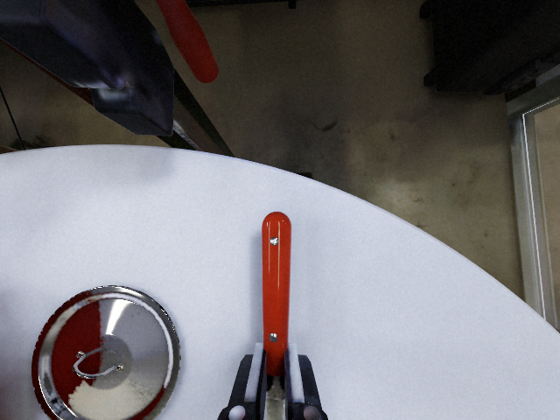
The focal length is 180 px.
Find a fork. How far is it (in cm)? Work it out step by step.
Position in the image: (273, 227)
Edges: (262, 315), (289, 315)
Apparent size = 289 - 262 = 27 px
True size ≈ 1.5 cm
Distance from the camera = focal length * true size / apparent size = 180 * 1.5 / 27 = 10.0 cm
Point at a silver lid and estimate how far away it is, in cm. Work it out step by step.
Position in the image: (100, 351)
Edges: (33, 352), (181, 352)
Apparent size = 181 - 33 = 148 px
True size ≈ 9.9 cm
Distance from the camera = focal length * true size / apparent size = 180 * 9.9 / 148 = 12.0 cm
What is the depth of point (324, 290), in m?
0.126
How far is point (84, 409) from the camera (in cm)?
12.0
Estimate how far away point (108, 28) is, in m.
0.066
